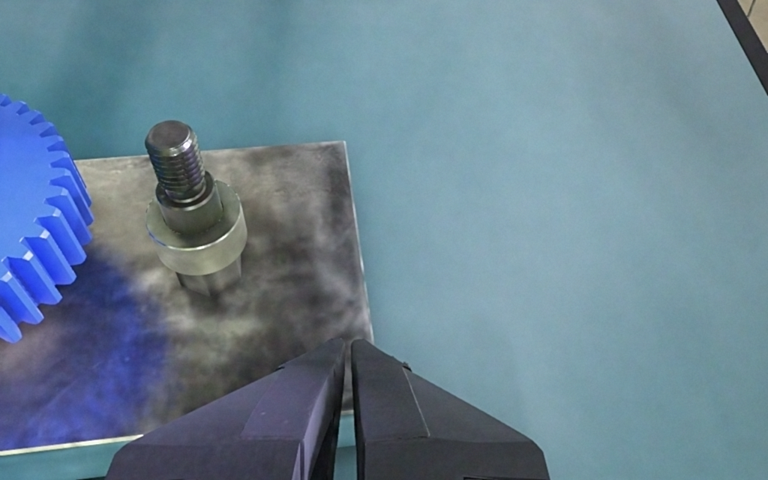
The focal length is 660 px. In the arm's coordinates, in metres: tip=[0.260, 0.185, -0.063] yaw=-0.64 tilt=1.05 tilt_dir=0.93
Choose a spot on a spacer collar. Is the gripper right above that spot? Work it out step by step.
Spacer collar: pixel (181, 247)
Going straight down, the gripper lands at: (348, 394)
Gap right in the image ≈ -0.042 m
Gap up in the image ≈ 0.028 m
Image right, in the arm's axes = (cos(yaw), sin(yaw)) = (cos(-0.64), sin(-0.64)) = (0.802, -0.597)
Image up, in the arm's axes = (-sin(yaw), cos(yaw)) = (0.597, 0.802)
Move = gap right × image right + gap up × image up = -0.042 × (0.802, -0.597) + 0.028 × (0.597, 0.802) = (-0.017, 0.048) m
New position = tip + move = (0.260, 0.185) + (-0.017, 0.048) = (0.243, 0.233) m
Distance to move = √((-0.017)² + 0.048²) = 0.051 m
Lined up (within 0.02 m)? 0.051 ≥ 0.02, so no
